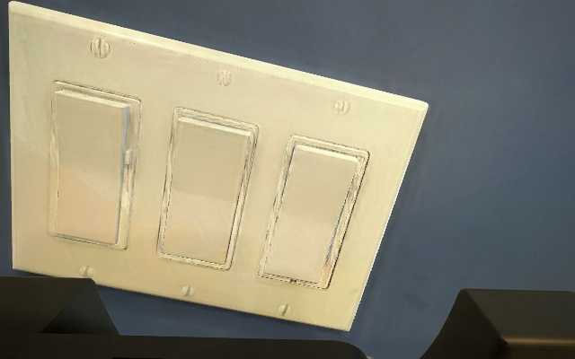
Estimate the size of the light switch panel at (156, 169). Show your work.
Actual size ≈ 15.8 cm
Edge pixels: (10, 134), (386, 226)
Apparent size = sqrt((386 - 10)^2 + (226 - 134)^2) = 387 px
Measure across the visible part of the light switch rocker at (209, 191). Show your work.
Actual size ≈ 2.8 cm
Edge pixels: (171, 184), (238, 197)
Apparent size = sqrt((238 - 171)^2 + (197 - 184)^2) = 68 px
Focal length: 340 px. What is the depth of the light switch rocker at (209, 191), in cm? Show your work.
Depth = focal length * actual size / apparent size = 340 * 2.8 / 68 = 14.0 cm
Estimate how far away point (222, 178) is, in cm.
13.6
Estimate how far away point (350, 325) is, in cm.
16.5
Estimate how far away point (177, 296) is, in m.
0.16
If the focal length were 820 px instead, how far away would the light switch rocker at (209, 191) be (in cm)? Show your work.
Depth = focal length * actual size / apparent size = 820 * 2.8 / 68 = 33.8 cm
